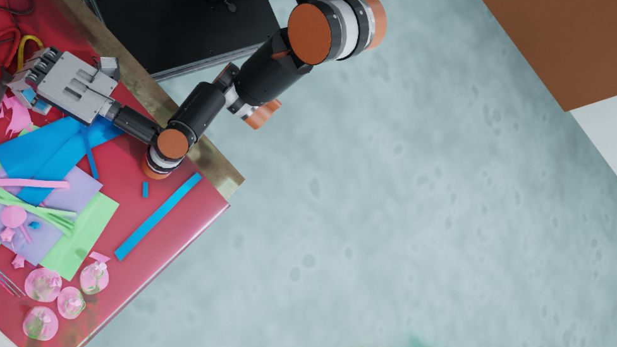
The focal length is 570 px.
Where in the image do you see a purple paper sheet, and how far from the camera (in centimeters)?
(38,246), 114.0 centimeters

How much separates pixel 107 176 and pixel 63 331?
327 millimetres

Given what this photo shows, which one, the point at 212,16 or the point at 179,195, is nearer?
the point at 179,195

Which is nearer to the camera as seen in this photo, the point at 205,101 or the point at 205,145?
the point at 205,101

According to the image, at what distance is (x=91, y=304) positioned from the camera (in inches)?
46.11

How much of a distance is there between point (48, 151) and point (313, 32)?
23.48 inches

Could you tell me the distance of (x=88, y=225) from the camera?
119.5 cm

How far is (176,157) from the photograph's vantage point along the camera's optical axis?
115.5cm

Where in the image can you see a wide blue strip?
(76, 146)

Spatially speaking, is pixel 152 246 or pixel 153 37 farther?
pixel 153 37

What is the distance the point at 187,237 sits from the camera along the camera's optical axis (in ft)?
4.248

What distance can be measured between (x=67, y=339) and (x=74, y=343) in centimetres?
1.5

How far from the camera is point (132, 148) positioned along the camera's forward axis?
50.06 inches

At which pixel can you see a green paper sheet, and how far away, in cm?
(76, 250), 117.5 cm

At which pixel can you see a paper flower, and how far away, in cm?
(70,296), 115.3 cm

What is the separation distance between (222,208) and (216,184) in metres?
0.058

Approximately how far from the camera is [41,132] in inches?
46.42

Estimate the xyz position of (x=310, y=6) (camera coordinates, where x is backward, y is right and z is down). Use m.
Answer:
(-1.094, 0.003, -0.318)

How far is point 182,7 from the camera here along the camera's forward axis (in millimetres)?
1794

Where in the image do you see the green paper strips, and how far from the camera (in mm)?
(5, 198), 1122 mm

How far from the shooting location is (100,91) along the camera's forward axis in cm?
111.5

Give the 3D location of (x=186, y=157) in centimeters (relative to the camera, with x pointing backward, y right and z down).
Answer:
(-132.9, -28.3, -3.7)

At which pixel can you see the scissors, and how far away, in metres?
(0, 89), 1.153 metres
